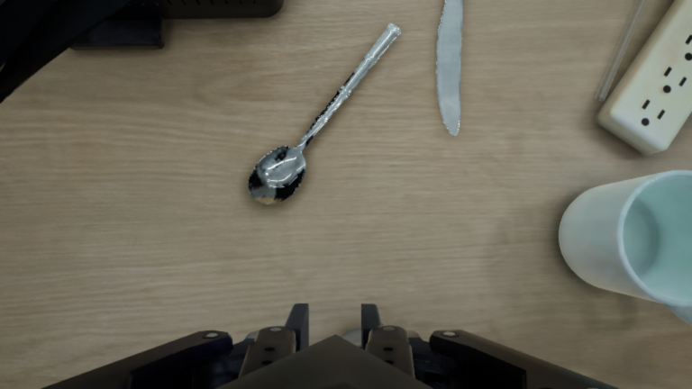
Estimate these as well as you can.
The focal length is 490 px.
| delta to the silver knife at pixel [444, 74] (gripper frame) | right 80 millimeters; up 143 millimeters; forward 179 millimeters |
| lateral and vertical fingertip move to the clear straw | right 199 millimeters; up 133 millimeters |
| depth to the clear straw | 370 millimeters |
